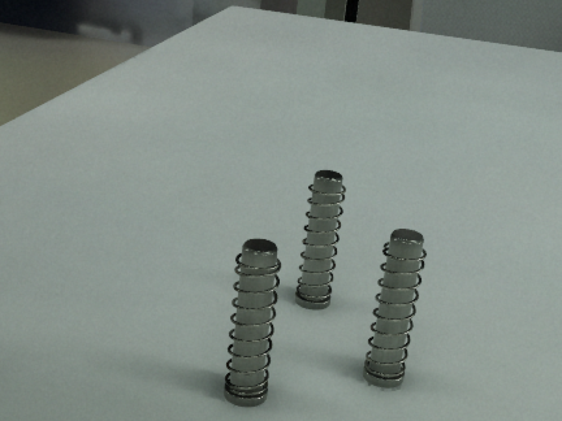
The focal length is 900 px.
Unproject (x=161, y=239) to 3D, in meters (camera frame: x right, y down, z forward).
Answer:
(-0.059, 0.015, 0.445)

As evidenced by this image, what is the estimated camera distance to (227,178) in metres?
0.536

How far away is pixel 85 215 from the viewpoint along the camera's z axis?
1.521 ft

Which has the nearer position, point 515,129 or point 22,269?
point 22,269

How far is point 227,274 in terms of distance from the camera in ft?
1.362

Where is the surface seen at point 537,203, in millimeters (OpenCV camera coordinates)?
(156, -4, 552)

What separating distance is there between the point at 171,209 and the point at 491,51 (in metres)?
0.620

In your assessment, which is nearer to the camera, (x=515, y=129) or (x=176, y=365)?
(x=176, y=365)

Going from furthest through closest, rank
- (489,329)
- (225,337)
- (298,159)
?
(298,159), (489,329), (225,337)

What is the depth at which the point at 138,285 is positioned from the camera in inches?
15.61

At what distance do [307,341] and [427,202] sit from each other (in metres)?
0.194

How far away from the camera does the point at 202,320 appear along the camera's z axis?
1.222 ft

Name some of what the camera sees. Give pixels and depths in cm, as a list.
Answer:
- metal pin [402,241]: 31.8 cm

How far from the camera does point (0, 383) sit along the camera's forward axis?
0.315 m

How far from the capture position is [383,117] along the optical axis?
0.700 m

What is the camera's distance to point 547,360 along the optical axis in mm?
371

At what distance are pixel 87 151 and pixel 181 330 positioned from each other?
0.226 m

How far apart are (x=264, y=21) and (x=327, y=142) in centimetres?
44.4
